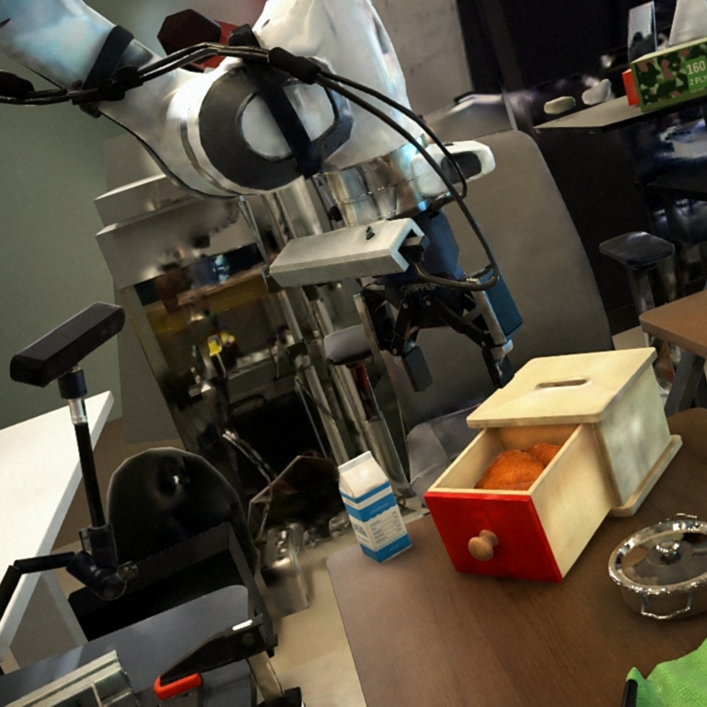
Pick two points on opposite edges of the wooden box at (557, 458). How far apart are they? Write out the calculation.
Actual span ≈ 27.8 cm
Edges: (449, 557), (653, 371)
Span in the image = √((653 − 449)² + (557 − 371)²) = 276 px
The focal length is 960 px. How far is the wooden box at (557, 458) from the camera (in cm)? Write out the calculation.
Depth = focal length × actual span ÷ span in the image = 960 × 27.8 ÷ 276 = 96.7 cm
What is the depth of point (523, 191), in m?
1.980
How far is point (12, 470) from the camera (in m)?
1.685
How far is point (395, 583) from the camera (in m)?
0.907
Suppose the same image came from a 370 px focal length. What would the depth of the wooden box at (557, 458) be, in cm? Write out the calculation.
Depth = focal length × actual span ÷ span in the image = 370 × 27.8 ÷ 276 = 37.3 cm
